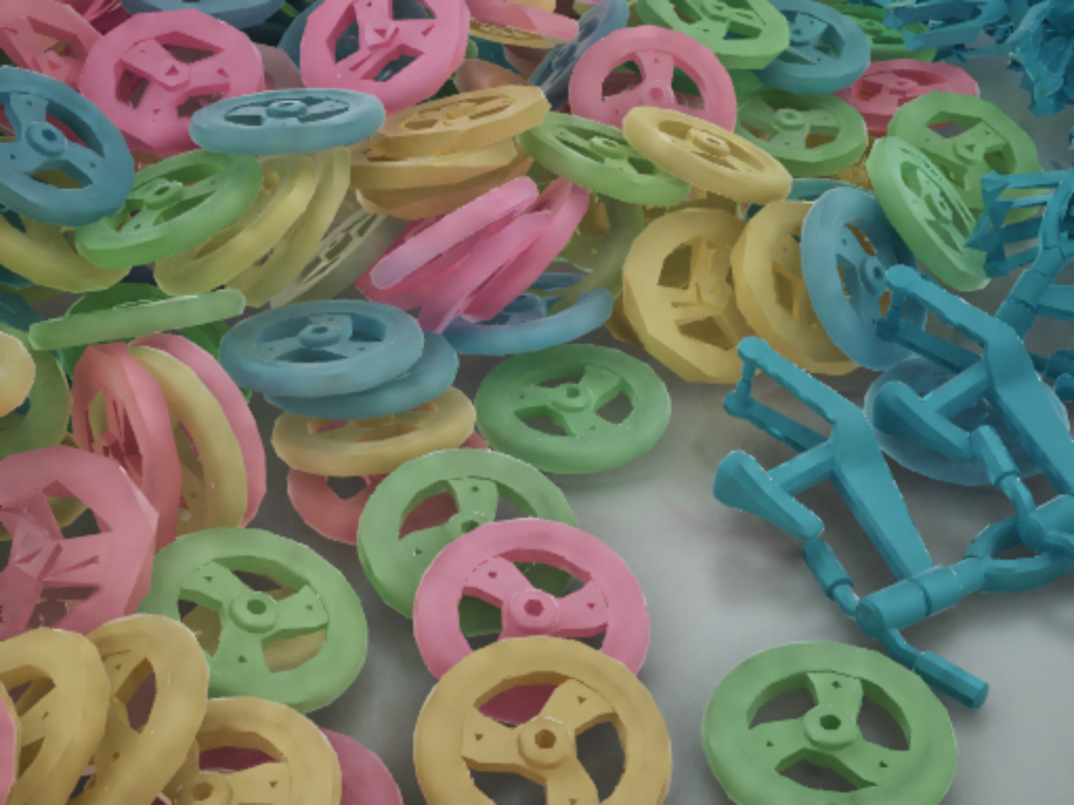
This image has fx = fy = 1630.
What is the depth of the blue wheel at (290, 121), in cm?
24.8
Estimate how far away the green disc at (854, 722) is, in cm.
19.8
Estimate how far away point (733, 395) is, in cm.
24.6
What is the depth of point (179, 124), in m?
0.266
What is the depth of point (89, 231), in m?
0.246
